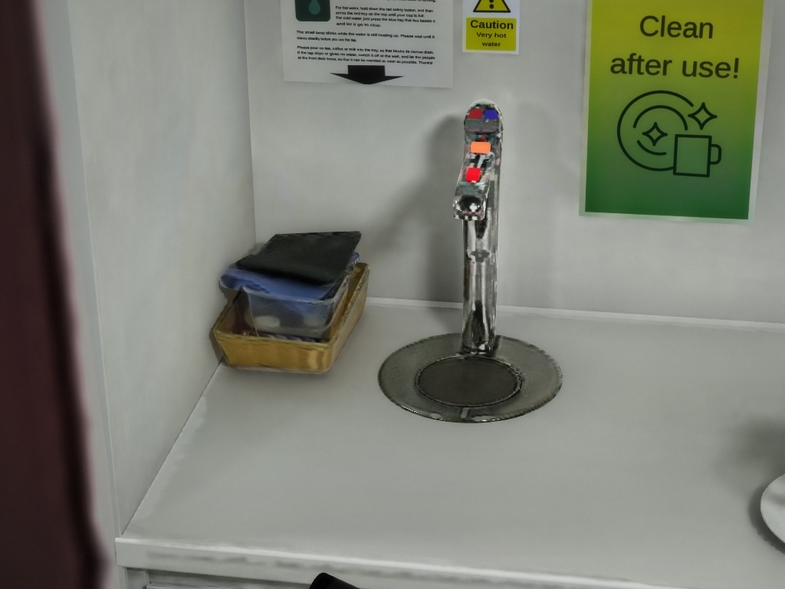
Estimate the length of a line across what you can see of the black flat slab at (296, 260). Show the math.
Real size ≈ 13.9 cm
Edge pixels: (234, 262), (349, 259)
Apparent size = sqrt((349 - 234)^2 + (262 - 259)^2) = 115 px
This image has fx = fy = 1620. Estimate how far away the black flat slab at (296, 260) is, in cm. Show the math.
Distance = focal length * real size / apparent size = 1620 * 13.9 / 115 = 195.8 cm
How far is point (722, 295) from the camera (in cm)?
203.1
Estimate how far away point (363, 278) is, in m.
1.98
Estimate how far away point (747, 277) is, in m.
2.02
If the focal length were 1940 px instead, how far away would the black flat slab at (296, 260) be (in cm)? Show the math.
Distance = focal length * real size / apparent size = 1940 * 13.9 / 115 = 234.5 cm
